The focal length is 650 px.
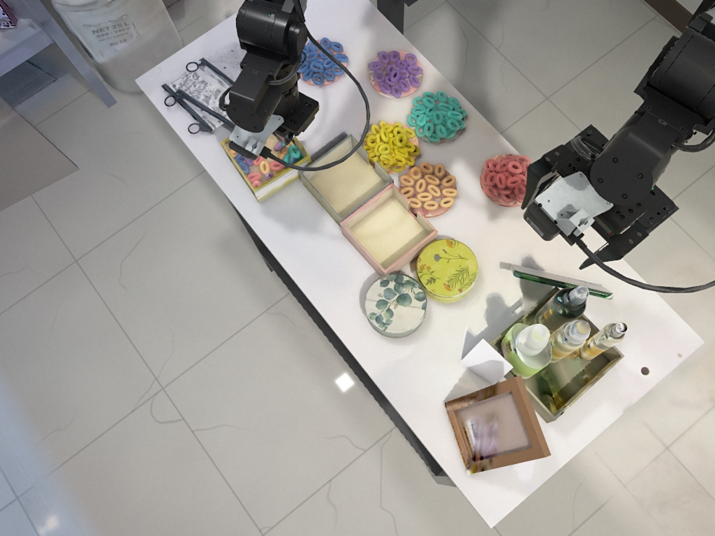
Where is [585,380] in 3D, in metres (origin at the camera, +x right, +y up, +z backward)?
(0.363, -0.179, -1.039)

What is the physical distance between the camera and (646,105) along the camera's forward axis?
0.609m

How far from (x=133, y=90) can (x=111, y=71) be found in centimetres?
12.6

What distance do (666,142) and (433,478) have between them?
1.689 metres

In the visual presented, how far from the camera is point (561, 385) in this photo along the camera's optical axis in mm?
1038

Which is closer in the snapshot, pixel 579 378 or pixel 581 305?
pixel 581 305

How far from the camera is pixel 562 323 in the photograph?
974mm

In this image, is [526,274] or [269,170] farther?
[269,170]

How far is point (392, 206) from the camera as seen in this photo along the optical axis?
1138 mm

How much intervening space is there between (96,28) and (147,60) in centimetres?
24.4

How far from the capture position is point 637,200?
0.604m

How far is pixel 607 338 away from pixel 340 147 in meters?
0.543

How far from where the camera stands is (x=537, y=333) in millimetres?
896

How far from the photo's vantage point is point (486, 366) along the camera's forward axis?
1026 millimetres

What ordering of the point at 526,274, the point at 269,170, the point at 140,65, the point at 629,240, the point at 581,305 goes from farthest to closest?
the point at 140,65 > the point at 269,170 > the point at 526,274 > the point at 581,305 > the point at 629,240

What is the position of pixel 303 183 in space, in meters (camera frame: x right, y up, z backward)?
(-0.096, 0.150, -1.157)

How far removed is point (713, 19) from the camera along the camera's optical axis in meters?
0.609
